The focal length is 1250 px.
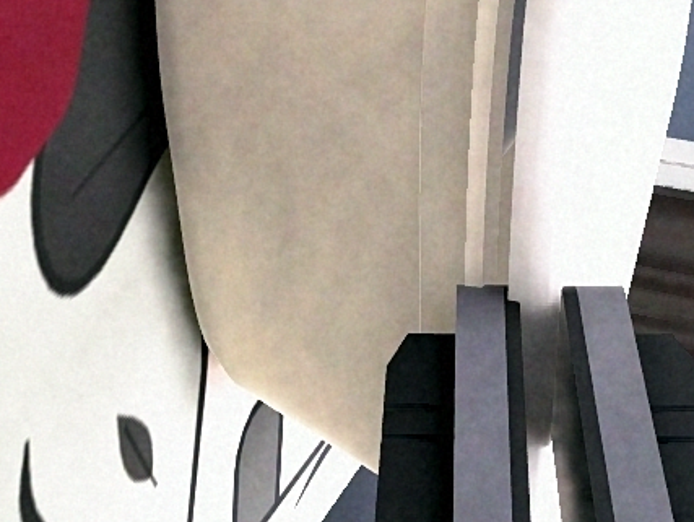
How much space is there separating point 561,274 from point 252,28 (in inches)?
1.72

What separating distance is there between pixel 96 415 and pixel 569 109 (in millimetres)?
75

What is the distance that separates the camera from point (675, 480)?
0.115 metres

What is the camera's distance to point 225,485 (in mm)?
207

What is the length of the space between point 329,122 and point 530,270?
0.029 m

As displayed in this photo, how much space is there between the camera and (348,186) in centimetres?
14.2

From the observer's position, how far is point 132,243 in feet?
0.523

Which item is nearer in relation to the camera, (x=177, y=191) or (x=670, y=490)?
(x=670, y=490)

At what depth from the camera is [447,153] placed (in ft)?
0.424

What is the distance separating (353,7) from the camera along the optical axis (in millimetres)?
130

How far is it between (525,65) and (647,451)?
0.037m

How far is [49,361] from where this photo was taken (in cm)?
14.6

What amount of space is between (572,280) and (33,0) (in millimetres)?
69

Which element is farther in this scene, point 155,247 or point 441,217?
point 155,247

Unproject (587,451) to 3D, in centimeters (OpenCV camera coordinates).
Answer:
(2.2, 1.7, 11.3)

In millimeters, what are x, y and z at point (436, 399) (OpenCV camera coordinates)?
(9, 14, 125)

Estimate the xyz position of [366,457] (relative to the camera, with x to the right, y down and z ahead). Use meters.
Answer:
(0.003, 0.027, 0.173)

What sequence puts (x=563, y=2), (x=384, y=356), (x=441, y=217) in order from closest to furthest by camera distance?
(x=563, y=2) → (x=441, y=217) → (x=384, y=356)

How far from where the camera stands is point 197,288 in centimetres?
17.3

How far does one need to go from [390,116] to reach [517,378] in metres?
0.032

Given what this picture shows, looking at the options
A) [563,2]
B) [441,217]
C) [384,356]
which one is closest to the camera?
[563,2]

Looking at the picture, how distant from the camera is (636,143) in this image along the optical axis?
8.38 inches
